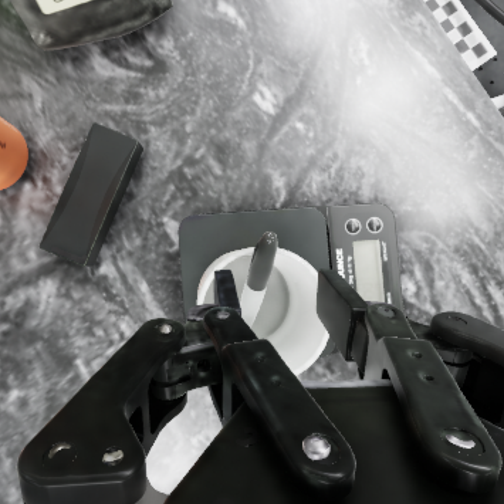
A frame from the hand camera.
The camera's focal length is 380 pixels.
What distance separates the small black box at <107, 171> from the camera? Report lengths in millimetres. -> 329 millimetres
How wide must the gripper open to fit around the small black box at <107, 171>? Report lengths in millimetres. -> 49 millimetres
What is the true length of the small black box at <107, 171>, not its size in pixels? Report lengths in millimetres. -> 117 millimetres
